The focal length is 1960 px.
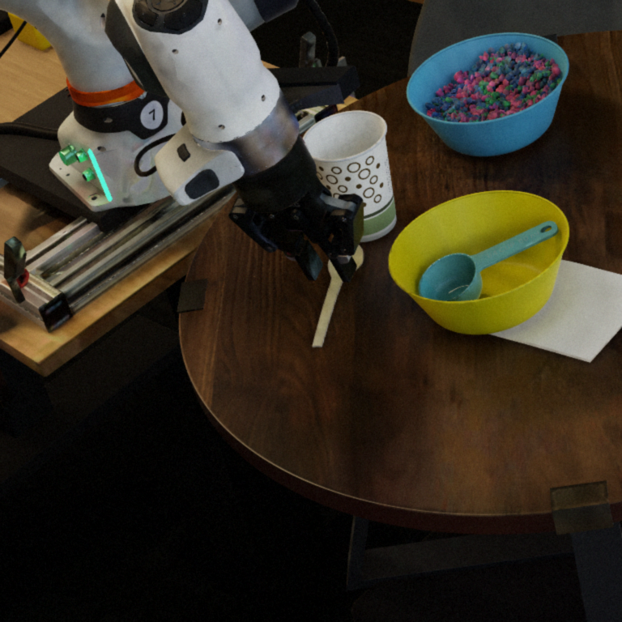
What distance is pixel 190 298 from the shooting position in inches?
78.73

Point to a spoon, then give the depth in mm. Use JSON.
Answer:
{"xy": [326, 317], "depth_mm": 1911}

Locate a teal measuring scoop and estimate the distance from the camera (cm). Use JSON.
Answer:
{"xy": [461, 274], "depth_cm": 189.3}

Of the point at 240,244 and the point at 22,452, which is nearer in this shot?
the point at 240,244

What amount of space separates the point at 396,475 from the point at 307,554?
4.050ft

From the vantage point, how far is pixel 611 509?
163.7cm

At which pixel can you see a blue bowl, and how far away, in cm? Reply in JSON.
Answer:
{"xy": [462, 57], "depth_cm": 214.5}

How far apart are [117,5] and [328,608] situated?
1.418 metres

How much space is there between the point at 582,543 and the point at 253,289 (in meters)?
0.418

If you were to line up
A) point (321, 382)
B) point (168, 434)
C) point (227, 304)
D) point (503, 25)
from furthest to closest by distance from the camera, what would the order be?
point (168, 434) → point (503, 25) → point (227, 304) → point (321, 382)

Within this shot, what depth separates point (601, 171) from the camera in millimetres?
2006

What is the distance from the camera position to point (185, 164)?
1696 millimetres

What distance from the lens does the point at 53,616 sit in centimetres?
321.6

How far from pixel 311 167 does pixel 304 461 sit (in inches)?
10.43

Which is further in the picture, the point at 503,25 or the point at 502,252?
the point at 503,25

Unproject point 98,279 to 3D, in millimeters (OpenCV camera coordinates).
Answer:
(-263, -39, 2419)

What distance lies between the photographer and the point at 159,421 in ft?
11.689

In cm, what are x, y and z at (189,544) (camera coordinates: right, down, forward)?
(-20.4, 39.2, 327.9)

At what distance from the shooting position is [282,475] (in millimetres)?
1770

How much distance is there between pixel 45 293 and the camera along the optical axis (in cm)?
240.1
